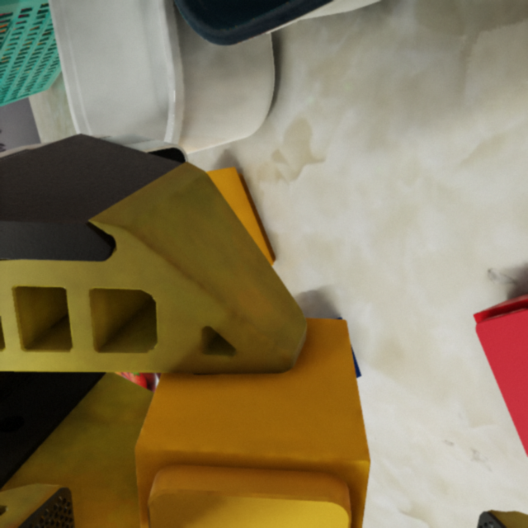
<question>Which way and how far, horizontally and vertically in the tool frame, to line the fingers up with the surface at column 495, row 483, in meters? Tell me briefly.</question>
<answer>Move 0.089m right and 0.104m down.</answer>
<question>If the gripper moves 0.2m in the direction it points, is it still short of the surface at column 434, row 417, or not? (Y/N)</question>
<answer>N.</answer>
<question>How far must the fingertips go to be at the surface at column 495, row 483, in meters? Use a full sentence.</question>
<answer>The separation between the fingertips and the surface at column 495, row 483 measures 0.187m.</answer>
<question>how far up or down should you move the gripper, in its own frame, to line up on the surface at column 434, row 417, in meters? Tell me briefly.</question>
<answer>You'd move 0.092m down.</answer>
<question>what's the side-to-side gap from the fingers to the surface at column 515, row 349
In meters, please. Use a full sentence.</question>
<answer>To line the gripper up with the surface at column 515, row 349, it needs to move 0.076m right.</answer>
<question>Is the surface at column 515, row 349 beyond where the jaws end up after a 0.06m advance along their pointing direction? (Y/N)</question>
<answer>Y.</answer>
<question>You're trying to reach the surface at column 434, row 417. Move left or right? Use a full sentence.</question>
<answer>To line up with the surface at column 434, row 417, the gripper must shift right.</answer>
